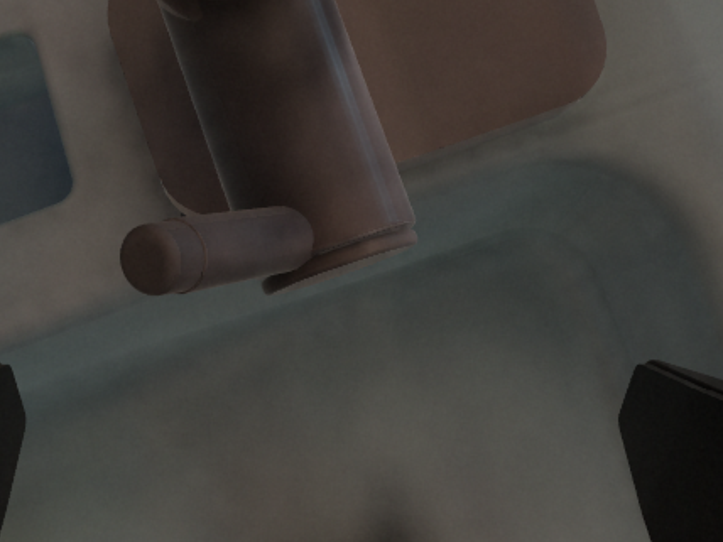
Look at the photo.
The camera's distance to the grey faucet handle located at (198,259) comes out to 12.5 centimetres.
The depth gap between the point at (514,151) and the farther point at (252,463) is 4.4 centimetres.
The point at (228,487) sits 24.9 centimetres from the camera.
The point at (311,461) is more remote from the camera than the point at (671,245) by 3.7 centimetres.
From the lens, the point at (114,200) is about 19.8 centimetres away.
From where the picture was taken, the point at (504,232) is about 25.4 centimetres away.
